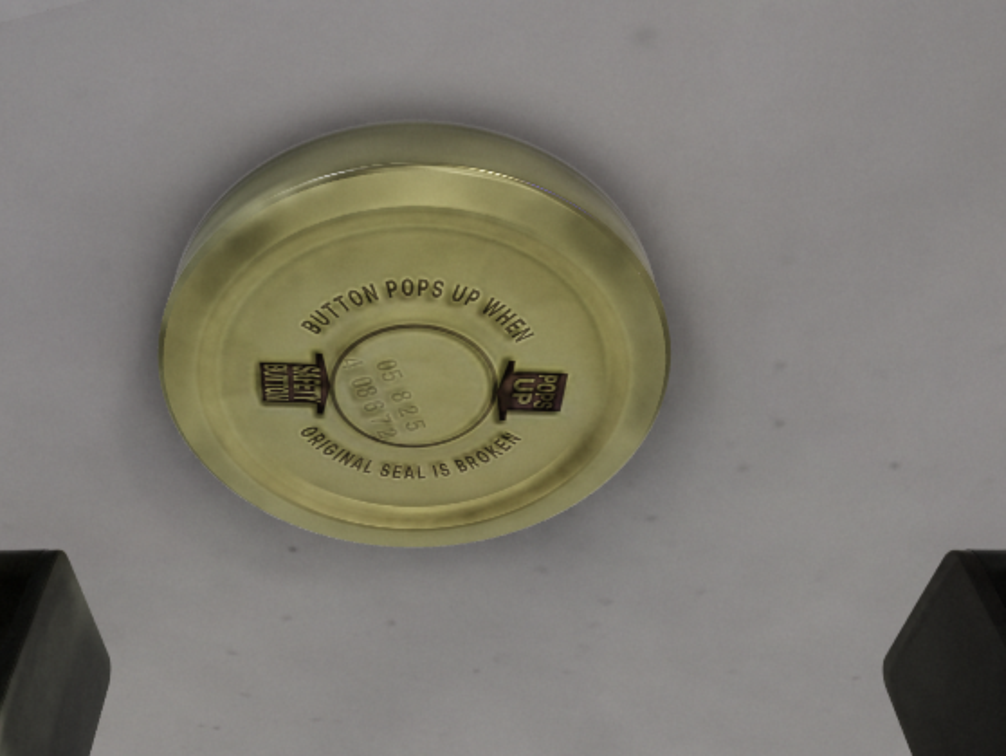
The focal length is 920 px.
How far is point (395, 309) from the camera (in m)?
0.111
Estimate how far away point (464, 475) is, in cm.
13.0
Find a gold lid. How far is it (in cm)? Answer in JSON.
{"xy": [375, 314], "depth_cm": 11.2}
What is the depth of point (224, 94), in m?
0.104
